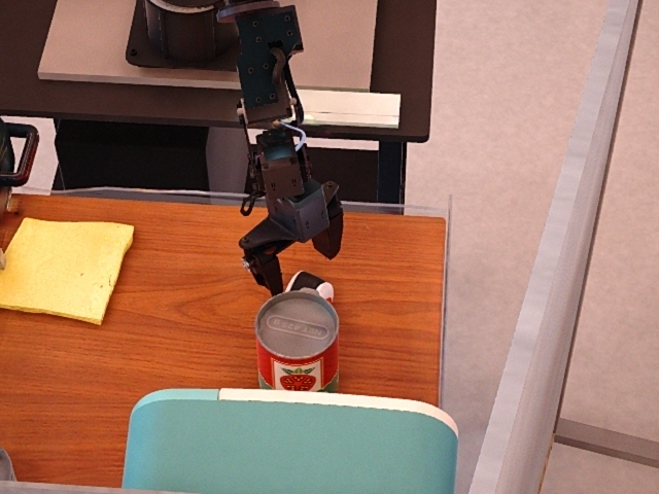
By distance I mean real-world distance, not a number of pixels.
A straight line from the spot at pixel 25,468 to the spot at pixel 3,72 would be 0.5 m long.
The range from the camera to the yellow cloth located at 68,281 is 1.3 m.
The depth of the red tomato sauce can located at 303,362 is 1.2 m.
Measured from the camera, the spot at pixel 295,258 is 1.3 m away.
